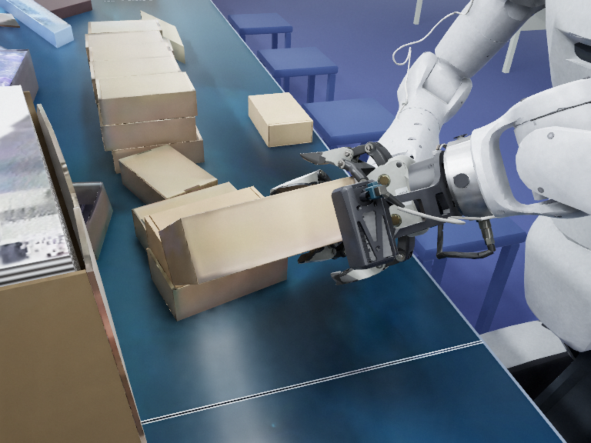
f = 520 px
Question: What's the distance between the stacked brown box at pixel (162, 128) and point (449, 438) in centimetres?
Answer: about 78.9 centimetres

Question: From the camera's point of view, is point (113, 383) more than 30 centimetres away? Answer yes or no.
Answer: yes

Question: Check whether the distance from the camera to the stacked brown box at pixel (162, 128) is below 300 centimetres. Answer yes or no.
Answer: yes

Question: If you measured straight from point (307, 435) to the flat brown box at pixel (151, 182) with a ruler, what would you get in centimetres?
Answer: about 55.5 centimetres

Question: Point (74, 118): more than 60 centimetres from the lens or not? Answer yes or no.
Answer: yes

